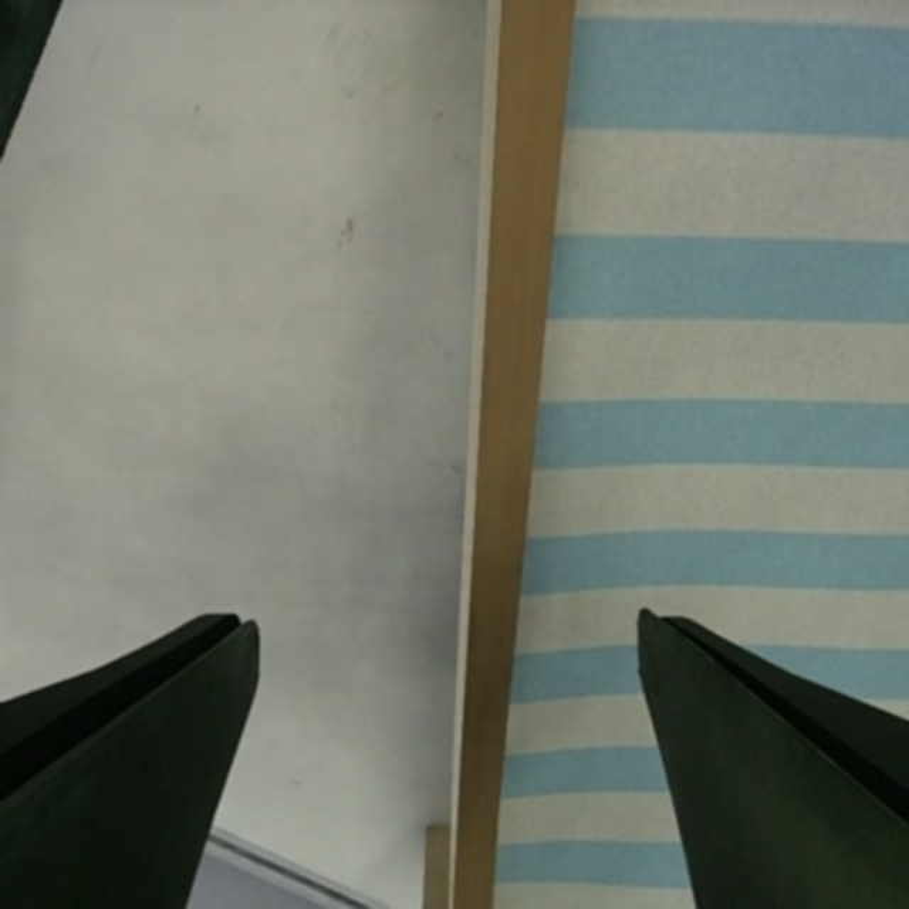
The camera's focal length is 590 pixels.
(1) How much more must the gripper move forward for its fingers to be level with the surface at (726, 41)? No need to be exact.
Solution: That'd be 1 inch.
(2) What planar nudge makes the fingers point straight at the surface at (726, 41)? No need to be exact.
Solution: 2 inches right and 5 inches up.
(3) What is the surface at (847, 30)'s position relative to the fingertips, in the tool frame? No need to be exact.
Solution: Go 3 inches right, 5 inches up and 1 inch forward.
